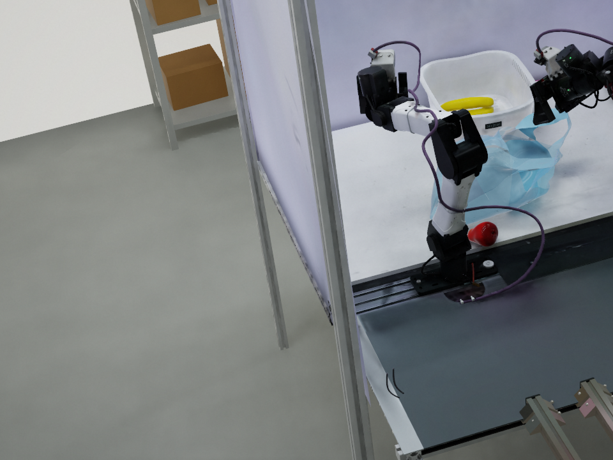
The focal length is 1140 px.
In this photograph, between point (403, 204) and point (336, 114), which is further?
point (336, 114)

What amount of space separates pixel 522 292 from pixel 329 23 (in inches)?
38.66

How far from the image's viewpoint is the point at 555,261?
8.800 feet

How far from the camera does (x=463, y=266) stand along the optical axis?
264.4 cm

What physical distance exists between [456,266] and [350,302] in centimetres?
42.4

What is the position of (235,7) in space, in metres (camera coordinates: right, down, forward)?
(-0.184, -0.582, 2.975)

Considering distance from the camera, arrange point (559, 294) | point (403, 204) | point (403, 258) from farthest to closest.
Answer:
point (403, 204)
point (403, 258)
point (559, 294)

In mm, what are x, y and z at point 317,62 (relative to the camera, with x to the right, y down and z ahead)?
(19, -294, 1997)

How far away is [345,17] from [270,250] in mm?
773

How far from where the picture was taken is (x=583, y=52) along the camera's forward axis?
3.402 m

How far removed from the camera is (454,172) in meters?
2.397

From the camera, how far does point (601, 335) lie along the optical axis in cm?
245.5

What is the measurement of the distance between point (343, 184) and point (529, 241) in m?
0.555

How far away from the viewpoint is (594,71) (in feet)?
8.555

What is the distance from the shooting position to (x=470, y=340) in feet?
8.194

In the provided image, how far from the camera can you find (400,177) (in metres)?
3.069

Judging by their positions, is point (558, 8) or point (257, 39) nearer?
point (257, 39)
